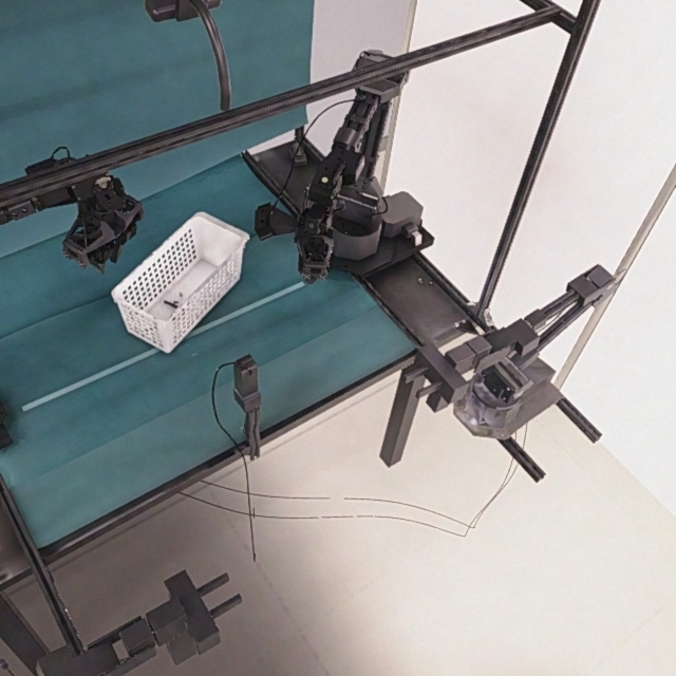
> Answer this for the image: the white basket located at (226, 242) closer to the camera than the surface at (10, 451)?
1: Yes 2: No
2: No
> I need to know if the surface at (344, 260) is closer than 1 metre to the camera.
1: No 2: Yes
1: No
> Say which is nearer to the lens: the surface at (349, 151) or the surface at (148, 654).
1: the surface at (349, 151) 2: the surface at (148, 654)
2: the surface at (148, 654)
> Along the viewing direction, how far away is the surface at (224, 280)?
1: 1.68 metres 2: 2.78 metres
1: 1.68 metres
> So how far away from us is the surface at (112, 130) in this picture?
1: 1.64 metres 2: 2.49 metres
1: 1.64 metres
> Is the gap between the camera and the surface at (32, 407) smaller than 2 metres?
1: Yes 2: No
1: Yes
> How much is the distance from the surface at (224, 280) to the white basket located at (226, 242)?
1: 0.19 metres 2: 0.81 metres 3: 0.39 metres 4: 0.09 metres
4: 0.09 metres
